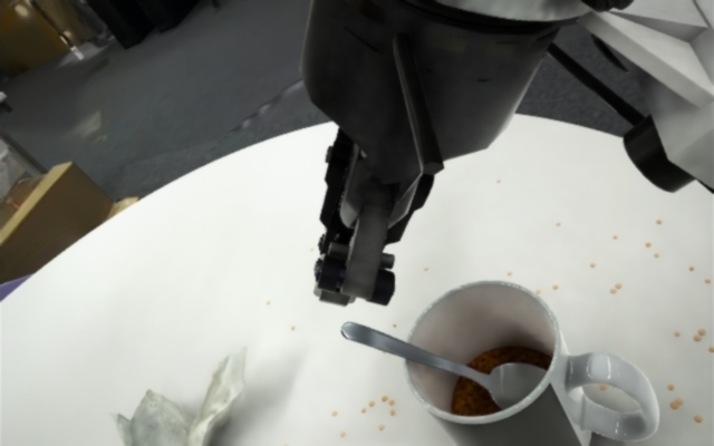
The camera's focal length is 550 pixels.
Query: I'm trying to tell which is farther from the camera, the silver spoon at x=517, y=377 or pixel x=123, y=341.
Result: Pixel x=123, y=341.
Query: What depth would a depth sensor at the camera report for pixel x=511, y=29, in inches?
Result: About 5.6 inches.
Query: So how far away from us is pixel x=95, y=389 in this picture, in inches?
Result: About 23.7 inches.
